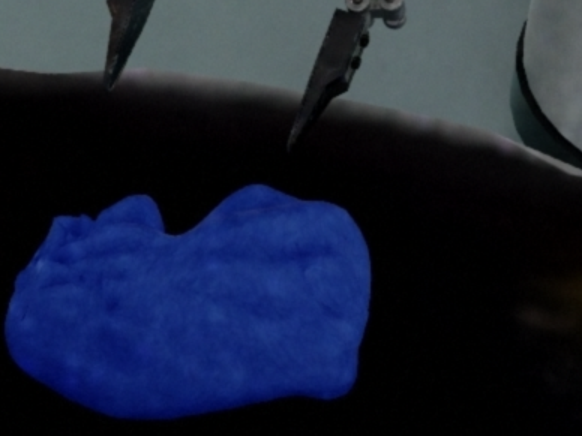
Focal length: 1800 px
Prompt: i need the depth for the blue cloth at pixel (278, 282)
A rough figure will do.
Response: I'd estimate 76 centimetres.

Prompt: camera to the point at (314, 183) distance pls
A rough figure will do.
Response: Maybe 85 centimetres.

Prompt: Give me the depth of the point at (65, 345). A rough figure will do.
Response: The camera is 74 centimetres from the point at (65, 345).

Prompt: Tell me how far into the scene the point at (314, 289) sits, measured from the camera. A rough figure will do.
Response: 76 centimetres, roughly.

